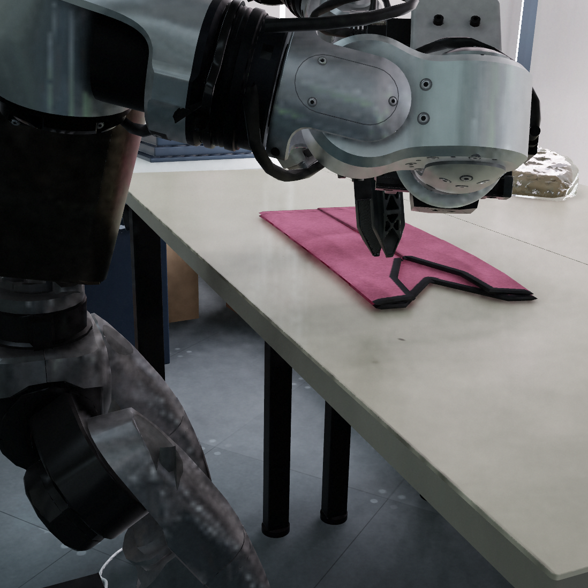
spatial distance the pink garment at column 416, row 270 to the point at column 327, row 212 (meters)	0.29
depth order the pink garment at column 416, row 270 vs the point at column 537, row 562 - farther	pink garment at column 416, row 270
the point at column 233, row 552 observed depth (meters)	0.69
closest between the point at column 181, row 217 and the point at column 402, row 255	point at column 402, row 255
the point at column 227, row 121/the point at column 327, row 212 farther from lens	point at column 327, row 212
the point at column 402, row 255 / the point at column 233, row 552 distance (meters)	0.36
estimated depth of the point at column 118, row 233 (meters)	2.39
